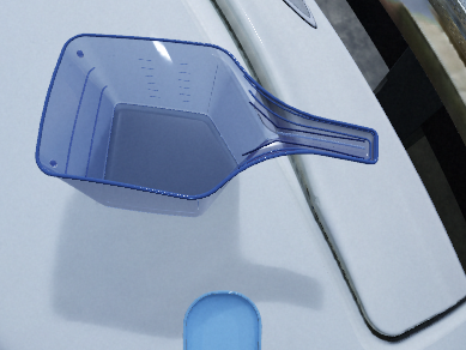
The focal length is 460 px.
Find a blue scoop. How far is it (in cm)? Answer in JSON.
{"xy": [125, 122], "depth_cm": 23.3}
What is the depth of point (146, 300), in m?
0.22
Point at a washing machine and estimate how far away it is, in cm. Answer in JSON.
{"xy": [393, 239], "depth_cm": 26.7}
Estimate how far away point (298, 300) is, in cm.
22.4
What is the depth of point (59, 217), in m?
0.23
